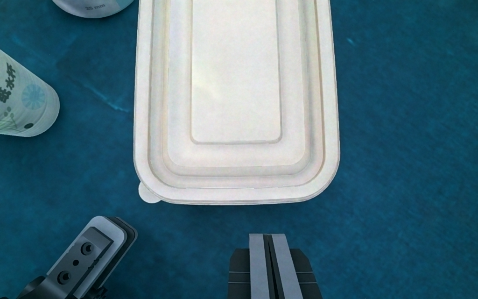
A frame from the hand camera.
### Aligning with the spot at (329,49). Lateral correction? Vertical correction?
right 47 millimetres, up 76 millimetres

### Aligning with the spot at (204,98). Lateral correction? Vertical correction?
left 32 millimetres, up 47 millimetres

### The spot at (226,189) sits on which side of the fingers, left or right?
left

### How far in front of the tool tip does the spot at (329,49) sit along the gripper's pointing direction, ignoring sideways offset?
101 millimetres

